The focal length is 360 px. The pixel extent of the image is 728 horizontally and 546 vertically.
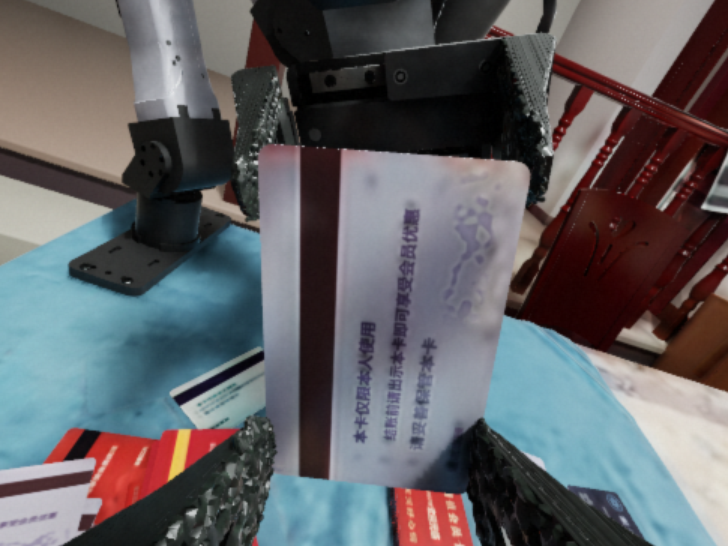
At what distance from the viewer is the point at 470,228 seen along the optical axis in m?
0.072

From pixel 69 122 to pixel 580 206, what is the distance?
1908mm

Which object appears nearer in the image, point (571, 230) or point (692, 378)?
point (571, 230)

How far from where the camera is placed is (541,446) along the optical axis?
1.182 feet

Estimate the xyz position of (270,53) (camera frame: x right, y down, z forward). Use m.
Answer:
(-0.280, -0.670, 1.067)

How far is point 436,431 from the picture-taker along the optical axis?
0.296ft

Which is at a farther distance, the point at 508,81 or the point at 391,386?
the point at 508,81

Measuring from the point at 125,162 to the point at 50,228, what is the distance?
1.131 feet

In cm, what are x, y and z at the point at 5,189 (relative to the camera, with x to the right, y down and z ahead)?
(-116.6, -27.4, 119.6)

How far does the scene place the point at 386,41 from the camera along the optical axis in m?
0.174

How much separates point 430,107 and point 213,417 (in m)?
0.259

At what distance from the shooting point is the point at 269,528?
9.07 inches

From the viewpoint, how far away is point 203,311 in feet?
1.190

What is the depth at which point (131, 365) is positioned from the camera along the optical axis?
0.290 metres

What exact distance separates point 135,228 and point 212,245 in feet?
0.284

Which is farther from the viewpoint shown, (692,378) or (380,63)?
(692,378)

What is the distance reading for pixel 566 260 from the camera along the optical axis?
3.636 ft
